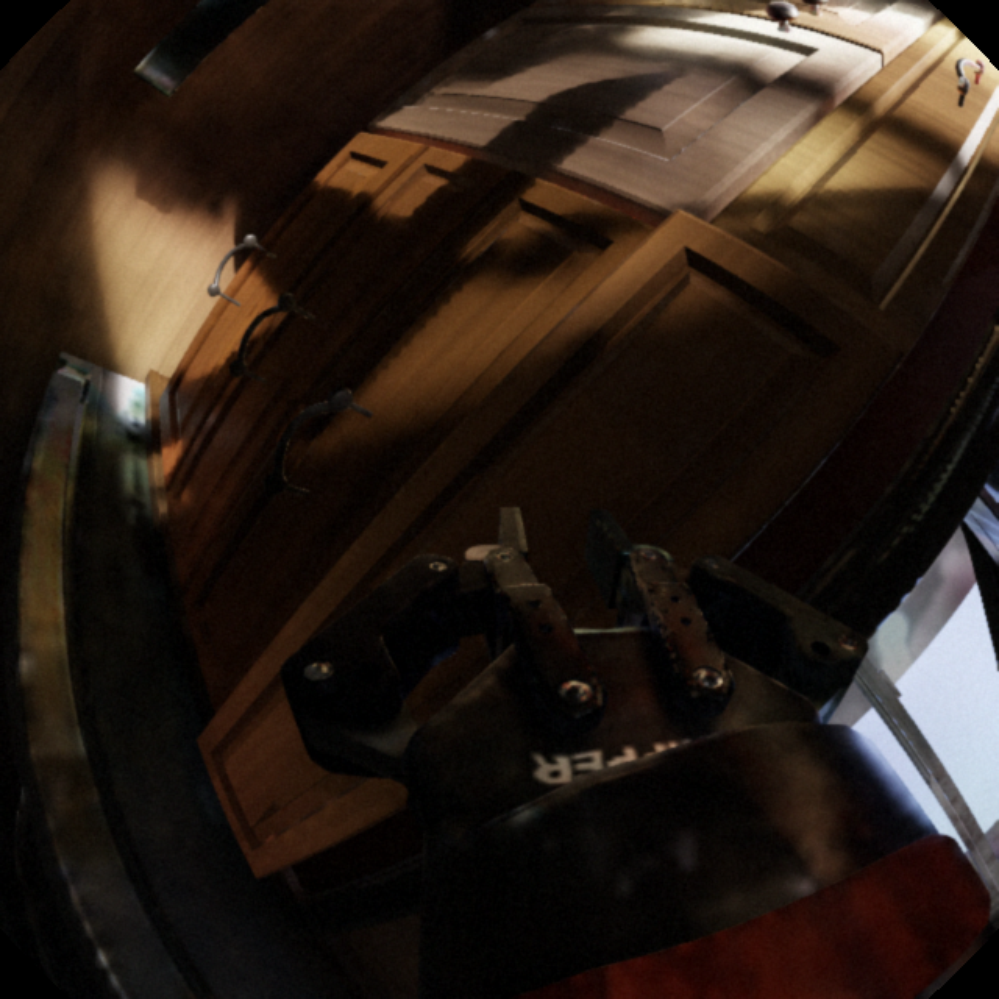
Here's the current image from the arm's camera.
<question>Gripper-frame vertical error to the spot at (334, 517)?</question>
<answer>In gripper coordinates, the vertical correction needed to align with the spot at (334, 517) is 47mm down.</answer>
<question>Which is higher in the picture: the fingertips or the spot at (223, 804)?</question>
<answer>In the picture, the fingertips appear higher than the spot at (223, 804).</answer>
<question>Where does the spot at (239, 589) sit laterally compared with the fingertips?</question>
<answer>It comes to 241mm to the left.</answer>
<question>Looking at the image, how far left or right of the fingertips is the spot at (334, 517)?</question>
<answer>Roughly 130mm to the left for the spot at (334, 517).</answer>
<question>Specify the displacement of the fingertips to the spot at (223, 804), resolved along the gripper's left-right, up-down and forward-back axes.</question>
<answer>249mm to the left, 260mm down and 16mm forward.</answer>
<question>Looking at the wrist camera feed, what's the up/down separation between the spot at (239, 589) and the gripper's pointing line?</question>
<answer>Move 124mm down.</answer>
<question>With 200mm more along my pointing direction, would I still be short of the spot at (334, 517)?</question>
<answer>No</answer>
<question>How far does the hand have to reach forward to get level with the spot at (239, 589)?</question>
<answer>About 152mm, forward only.</answer>
